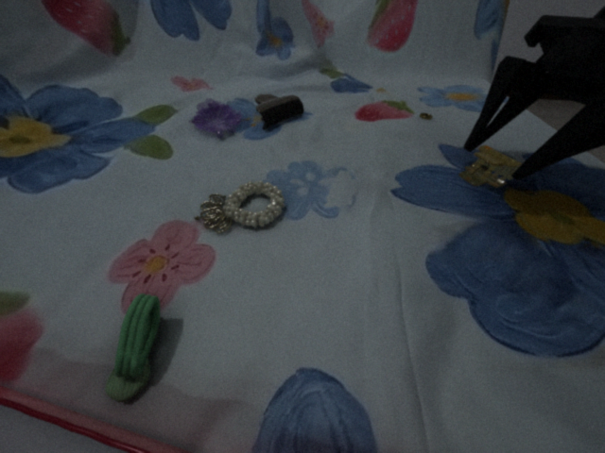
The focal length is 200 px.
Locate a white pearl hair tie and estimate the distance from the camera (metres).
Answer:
(233, 209), 0.196 metres

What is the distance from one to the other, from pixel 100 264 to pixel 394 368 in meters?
0.233

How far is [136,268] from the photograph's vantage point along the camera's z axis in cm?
16.4

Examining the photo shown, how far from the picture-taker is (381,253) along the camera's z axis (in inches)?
6.66

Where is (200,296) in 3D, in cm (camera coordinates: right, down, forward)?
(-7.7, 5.4, 15.4)

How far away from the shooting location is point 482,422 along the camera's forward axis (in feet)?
0.337

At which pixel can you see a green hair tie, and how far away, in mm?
(139, 327), 113 mm

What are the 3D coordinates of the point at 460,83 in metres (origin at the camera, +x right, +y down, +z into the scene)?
(0.369, -0.334, 0.471)

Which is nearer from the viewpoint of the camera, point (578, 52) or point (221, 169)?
point (578, 52)

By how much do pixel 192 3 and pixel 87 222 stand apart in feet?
2.049

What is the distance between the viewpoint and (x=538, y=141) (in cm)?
28.5

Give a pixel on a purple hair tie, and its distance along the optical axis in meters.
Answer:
(218, 119), 0.328 meters

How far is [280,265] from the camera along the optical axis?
0.171 meters

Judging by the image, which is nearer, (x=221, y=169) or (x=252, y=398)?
(x=252, y=398)

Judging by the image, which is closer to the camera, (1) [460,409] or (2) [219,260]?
(1) [460,409]

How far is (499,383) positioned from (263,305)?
14.4 centimetres

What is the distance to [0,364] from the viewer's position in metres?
0.127

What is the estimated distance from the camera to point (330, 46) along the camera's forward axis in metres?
0.598

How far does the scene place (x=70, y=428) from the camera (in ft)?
0.281

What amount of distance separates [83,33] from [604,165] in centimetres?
80.6
